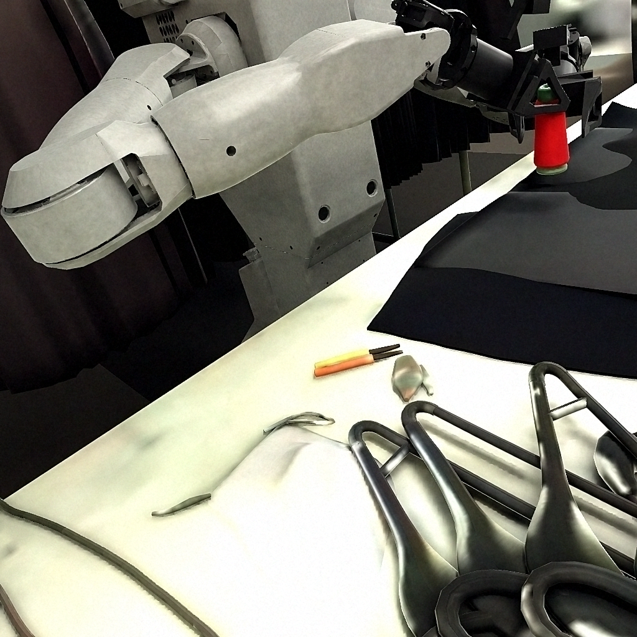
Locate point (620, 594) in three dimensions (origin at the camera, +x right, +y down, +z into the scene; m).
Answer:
(0.187, 0.171, 0.369)

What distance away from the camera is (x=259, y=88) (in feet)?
1.98

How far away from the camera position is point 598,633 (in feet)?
1.19

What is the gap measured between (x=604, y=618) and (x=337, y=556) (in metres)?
0.20

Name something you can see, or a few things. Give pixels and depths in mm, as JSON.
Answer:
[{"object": "black garment", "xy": [558, 221], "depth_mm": 821}, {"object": "black plastic hanger", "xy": [563, 571], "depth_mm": 384}, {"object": "red thread cone", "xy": [553, 128], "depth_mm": 769}]

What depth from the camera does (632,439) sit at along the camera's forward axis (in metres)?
0.47

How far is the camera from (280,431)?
0.63 m

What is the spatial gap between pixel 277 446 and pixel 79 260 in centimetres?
26.7

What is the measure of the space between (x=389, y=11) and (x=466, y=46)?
0.51 metres

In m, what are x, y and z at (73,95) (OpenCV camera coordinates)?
(-0.619, -0.564, 1.505)

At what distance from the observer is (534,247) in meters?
0.78

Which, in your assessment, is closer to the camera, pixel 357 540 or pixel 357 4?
pixel 357 540

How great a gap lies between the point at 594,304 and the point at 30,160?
604mm

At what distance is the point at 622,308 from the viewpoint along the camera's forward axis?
2.100 ft

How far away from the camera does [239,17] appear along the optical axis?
2.963ft

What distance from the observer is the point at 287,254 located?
3.784 feet

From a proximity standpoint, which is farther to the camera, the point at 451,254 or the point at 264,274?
the point at 264,274

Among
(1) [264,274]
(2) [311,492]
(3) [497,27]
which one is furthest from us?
(3) [497,27]
